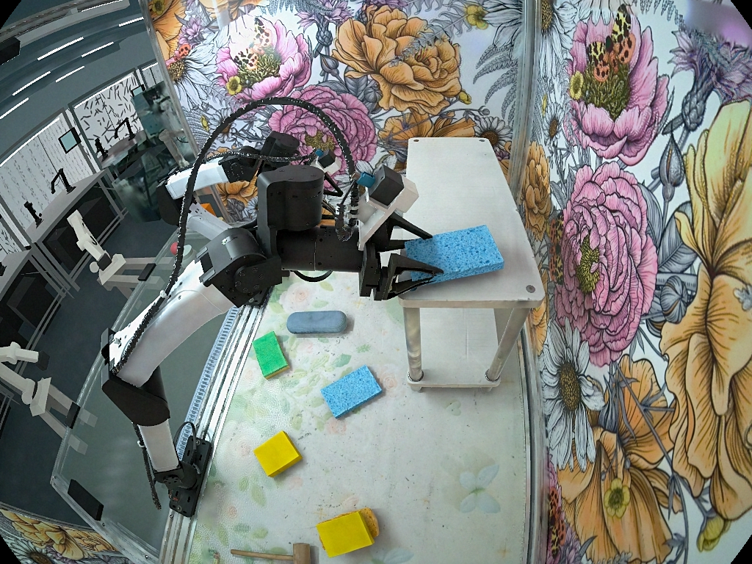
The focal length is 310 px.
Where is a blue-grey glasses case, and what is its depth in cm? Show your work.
Location: (314, 318)
Opposite edges: (286, 323), (347, 321)
Apparent size = sqrt((347 - 286)^2 + (323 - 321)^2) = 61 px
True size ≈ 15.9 cm
Depth = focal length * true size / apparent size = 310 * 15.9 / 61 = 80.8 cm
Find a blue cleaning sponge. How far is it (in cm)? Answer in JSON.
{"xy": [443, 252], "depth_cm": 40.4}
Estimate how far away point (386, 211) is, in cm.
32.7
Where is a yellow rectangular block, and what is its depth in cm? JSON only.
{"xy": [280, 443], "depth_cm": 58.0}
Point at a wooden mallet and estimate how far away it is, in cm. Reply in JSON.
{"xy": [301, 552], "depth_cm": 41.8}
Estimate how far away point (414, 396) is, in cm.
64.9
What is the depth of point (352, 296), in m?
0.86
